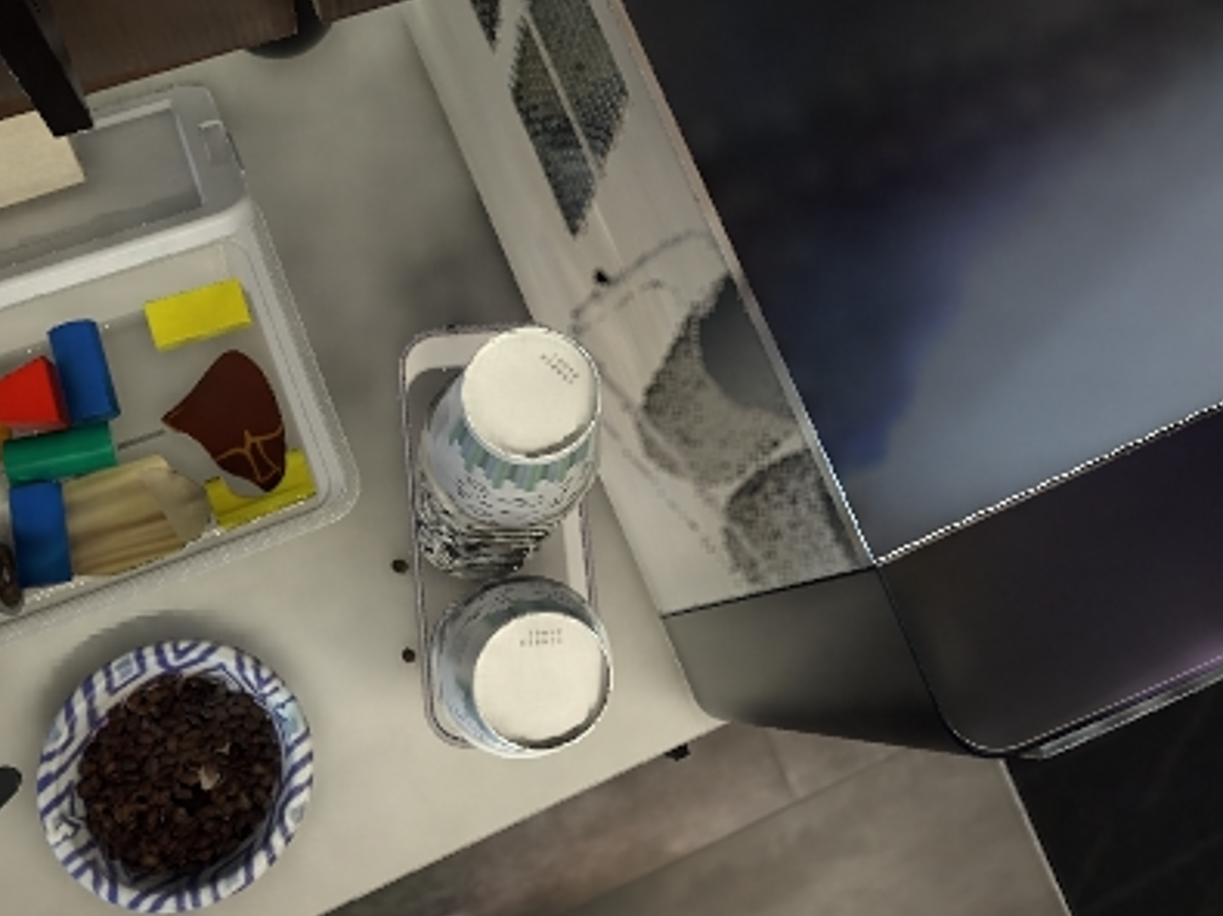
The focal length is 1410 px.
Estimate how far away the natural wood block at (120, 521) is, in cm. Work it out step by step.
Real span ~ 6.3 cm
Opposite edges: (110, 467), (130, 569)
Apparent span = sqrt((130 - 110)**2 + (569 - 467)**2) = 104 px
Depth = focal length * real span / apparent span = 1410 * 6.3 / 104 = 85.4 cm
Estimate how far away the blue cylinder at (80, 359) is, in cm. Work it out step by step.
Real span ~ 6.3 cm
Opposite edges: (70, 322), (96, 420)
Apparent span = sqrt((96 - 70)**2 + (420 - 322)**2) = 101 px
Depth = focal length * real span / apparent span = 1410 * 6.3 / 101 = 88.0 cm
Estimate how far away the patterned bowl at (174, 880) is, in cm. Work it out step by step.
Real span ~ 15.1 cm
Opposite edges: (37, 775), (312, 775)
Apparent span = 312 - 37 = 275 px
Depth = focal length * real span / apparent span = 1410 * 15.1 / 275 = 77.4 cm
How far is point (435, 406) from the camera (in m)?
0.691
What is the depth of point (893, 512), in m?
0.494
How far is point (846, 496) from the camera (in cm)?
49.2
